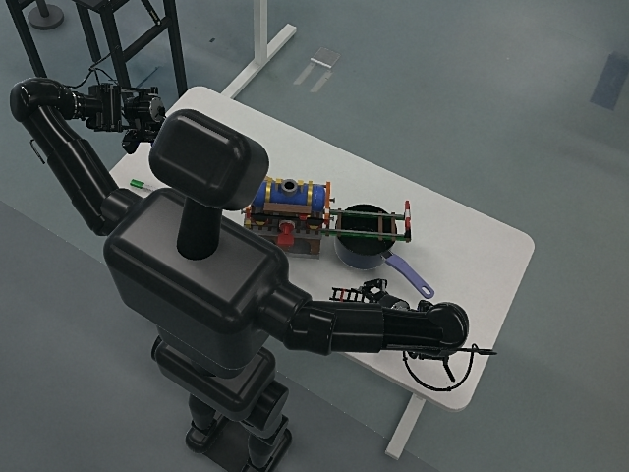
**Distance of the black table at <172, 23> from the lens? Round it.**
roughly 2.6 meters

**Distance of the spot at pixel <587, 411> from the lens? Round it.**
roughly 2.4 meters

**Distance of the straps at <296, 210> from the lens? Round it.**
roughly 1.6 meters

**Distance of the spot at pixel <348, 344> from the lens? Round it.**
roughly 1.1 meters

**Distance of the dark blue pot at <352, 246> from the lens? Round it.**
roughly 1.8 meters

